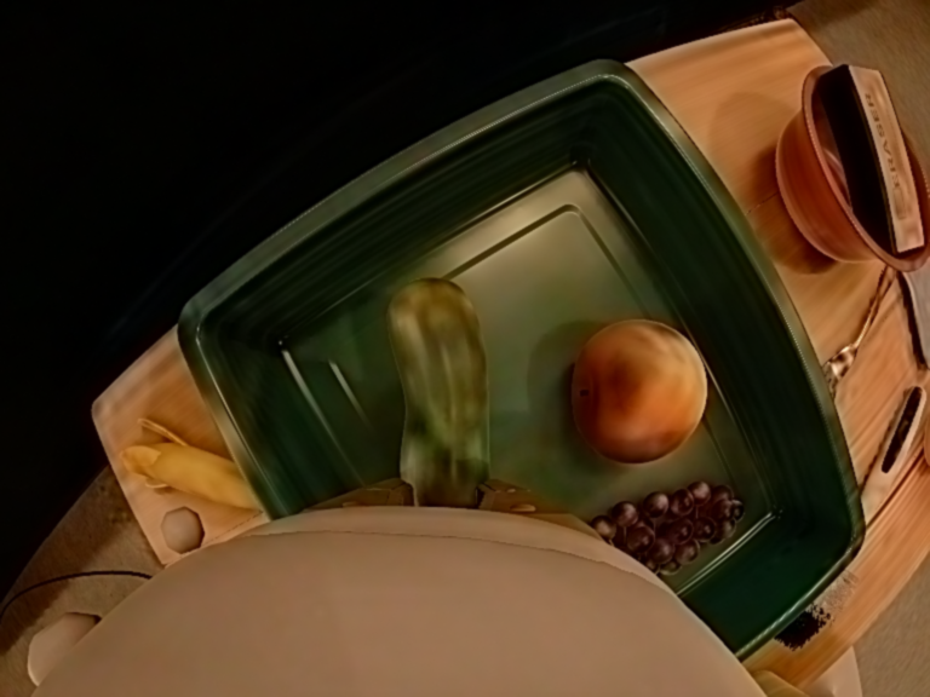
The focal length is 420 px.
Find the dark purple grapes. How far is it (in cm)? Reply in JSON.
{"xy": [642, 536], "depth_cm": 21.1}
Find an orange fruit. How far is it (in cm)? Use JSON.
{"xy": [653, 385], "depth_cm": 16.9}
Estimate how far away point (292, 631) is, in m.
0.03
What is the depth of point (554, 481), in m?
0.24
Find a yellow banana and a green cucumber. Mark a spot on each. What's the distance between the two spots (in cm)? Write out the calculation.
Yellow banana: at (228, 478), depth ~ 22.5 cm
Green cucumber: at (457, 401), depth ~ 14.7 cm
Gap across the image ~ 15.7 cm
Depth gap = 22.5 - 14.7 = 7.8 cm
Straight-line distance = sqrt(gap across the image**2 + depth gap**2) = sqrt(15.7**2 + 7.8**2) = 17.5 cm
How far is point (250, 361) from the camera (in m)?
0.21
